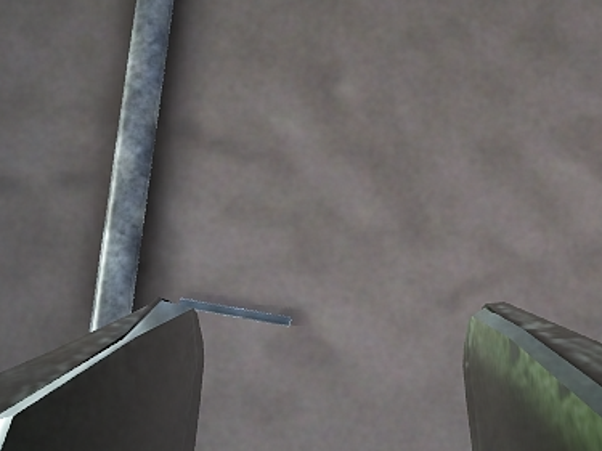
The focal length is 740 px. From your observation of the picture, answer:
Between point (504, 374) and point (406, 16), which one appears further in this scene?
point (406, 16)

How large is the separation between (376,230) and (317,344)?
0.034 m

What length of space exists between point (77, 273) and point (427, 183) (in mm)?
97

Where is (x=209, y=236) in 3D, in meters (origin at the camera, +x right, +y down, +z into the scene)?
(-0.025, 0.003, 0.201)

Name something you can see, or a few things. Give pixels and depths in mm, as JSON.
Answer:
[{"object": "thin gray metal rod", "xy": [150, 34], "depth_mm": 201}]

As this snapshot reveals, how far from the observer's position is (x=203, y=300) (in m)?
0.199

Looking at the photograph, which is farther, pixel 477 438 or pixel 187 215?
pixel 187 215

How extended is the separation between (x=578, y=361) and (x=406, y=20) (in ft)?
0.539

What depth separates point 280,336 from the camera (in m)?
0.197

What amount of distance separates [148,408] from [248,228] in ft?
0.427

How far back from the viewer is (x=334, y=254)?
20.0 centimetres

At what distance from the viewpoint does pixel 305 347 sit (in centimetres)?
19.7

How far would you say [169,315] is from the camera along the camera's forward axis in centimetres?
8.4

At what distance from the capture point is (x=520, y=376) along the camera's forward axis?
0.219 feet

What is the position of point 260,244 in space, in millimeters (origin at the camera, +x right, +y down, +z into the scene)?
(-11, 5, 201)

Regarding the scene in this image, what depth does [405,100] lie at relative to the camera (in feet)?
0.674

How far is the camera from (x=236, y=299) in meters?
0.199
